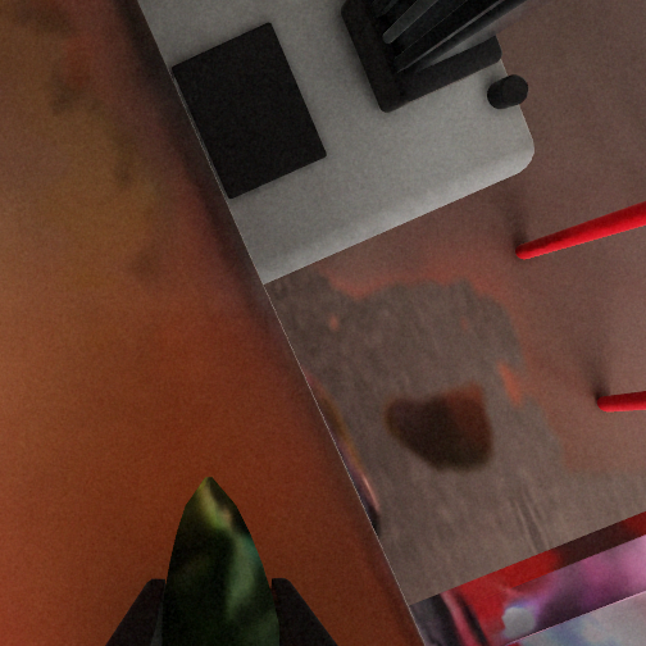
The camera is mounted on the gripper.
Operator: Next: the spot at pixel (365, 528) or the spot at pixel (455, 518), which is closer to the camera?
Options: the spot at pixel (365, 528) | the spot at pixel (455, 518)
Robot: the spot at pixel (365, 528)
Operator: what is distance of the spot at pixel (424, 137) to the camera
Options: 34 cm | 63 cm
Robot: 63 cm
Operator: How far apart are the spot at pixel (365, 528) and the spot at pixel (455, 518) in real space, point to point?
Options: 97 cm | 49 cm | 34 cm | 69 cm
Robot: 97 cm
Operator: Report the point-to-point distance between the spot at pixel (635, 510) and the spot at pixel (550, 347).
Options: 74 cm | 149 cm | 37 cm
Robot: 37 cm
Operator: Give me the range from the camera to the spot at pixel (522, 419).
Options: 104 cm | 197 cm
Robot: 104 cm
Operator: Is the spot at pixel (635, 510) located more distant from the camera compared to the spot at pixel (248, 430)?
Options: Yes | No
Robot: Yes
